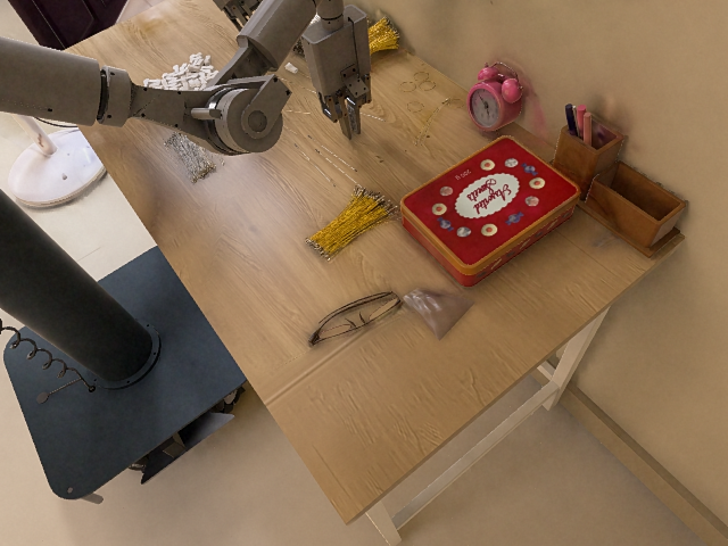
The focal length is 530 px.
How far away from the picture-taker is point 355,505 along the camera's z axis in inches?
24.29

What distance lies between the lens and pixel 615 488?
1265 mm

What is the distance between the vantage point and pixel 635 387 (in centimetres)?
109.1

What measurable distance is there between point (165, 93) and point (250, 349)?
36.6 cm

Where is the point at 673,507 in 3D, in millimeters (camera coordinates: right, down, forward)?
(704, 534, 1206)

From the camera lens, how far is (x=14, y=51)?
1.388 feet

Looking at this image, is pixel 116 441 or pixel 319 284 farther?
pixel 116 441

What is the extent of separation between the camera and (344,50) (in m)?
0.79

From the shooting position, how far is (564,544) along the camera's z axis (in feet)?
3.99

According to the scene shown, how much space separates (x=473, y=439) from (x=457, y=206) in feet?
2.65

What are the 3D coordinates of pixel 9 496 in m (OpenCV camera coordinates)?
(-0.956, 0.603, 1.432)

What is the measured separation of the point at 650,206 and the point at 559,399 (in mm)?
754

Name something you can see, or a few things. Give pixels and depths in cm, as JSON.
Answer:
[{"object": "brown wooden pen holder", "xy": [610, 201], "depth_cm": 75.1}, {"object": "pink alarm clock", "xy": [494, 105], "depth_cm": 86.5}, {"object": "small plastic pouch", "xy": [429, 309], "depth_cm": 73.3}]

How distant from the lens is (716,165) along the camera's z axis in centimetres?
65.4

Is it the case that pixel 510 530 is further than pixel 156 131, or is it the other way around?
pixel 510 530

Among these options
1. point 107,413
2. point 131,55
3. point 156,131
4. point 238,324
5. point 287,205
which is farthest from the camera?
point 107,413

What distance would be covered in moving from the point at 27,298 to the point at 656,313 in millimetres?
1112

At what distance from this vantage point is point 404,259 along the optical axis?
2.601 ft
